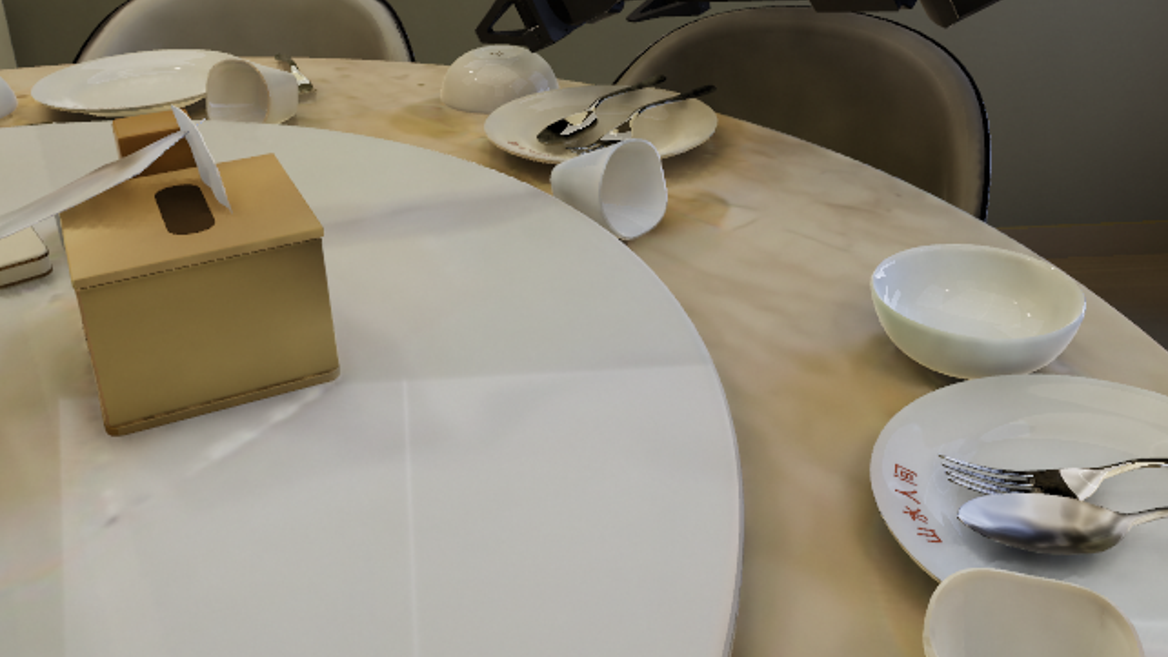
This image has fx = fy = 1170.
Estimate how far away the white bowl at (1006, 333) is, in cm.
63.9
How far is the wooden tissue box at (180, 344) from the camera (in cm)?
56.4
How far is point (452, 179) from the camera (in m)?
0.888
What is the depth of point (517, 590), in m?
0.481
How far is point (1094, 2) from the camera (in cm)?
229.9
